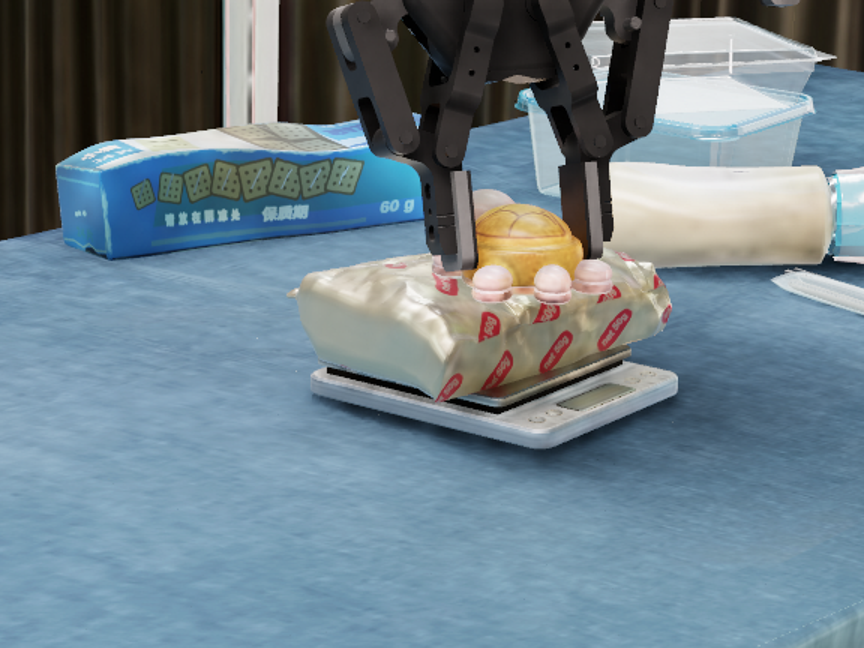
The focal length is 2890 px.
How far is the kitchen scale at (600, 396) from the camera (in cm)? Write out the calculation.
True span ≈ 13.2 cm
Edge pixels: (366, 406), (676, 392)
Span in the image = √((676 - 366)² + (406 - 392)²) = 310 px
Distance from the camera = focal length × true span / span in the image = 2890 × 13.2 / 310 = 123.1 cm
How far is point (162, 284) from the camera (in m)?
1.386
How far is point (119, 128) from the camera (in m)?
1.774
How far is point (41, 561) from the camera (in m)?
1.027
